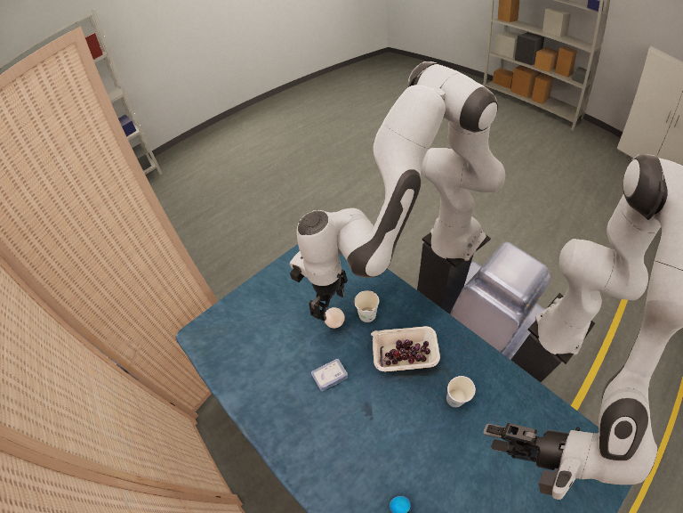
1. In this picture, how far from the camera is the plastic box seen at (327, 370), in m?
0.939 metres
2. How far is the white paper cup seen at (367, 298) from me, looking through this camera, in m?
1.064 metres
3. Is the point at (100, 489) nearer the camera than the point at (91, 101), or is it the reverse?
The point at (100, 489)
4. Which is farther away in this picture, the point at (316, 178) or the point at (420, 302)?
The point at (316, 178)
5. What's the distance between the point at (415, 512) and the white paper cup seen at (367, 298), in m?
0.634 metres
6. Range to the point at (415, 512), in m?
0.686 metres
